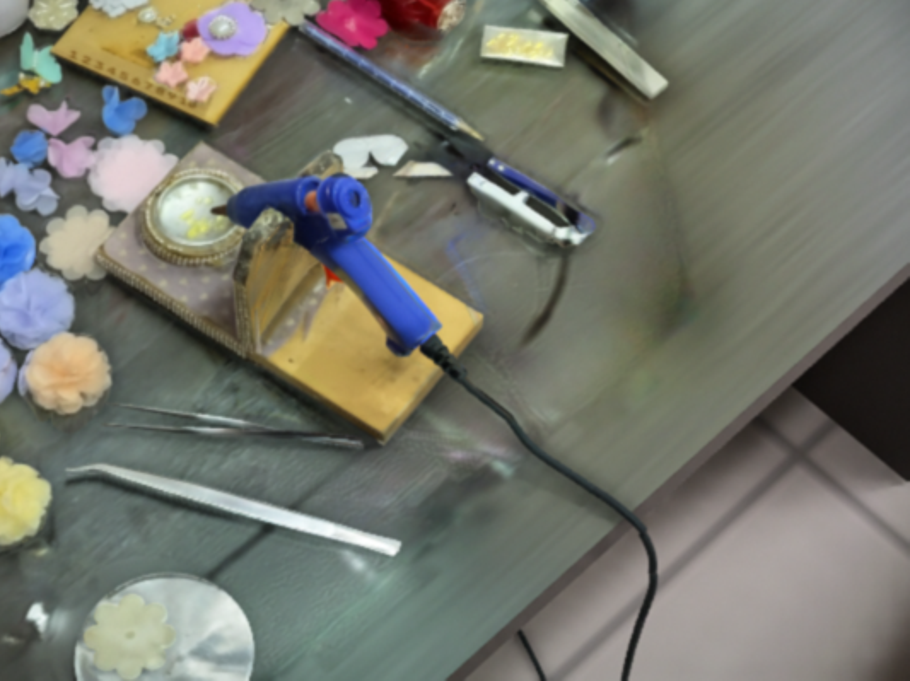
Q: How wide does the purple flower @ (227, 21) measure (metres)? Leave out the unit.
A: 0.04
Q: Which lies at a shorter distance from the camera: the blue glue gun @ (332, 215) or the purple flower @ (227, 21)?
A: blue glue gun
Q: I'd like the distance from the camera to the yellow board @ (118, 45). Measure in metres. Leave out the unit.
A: 1.26
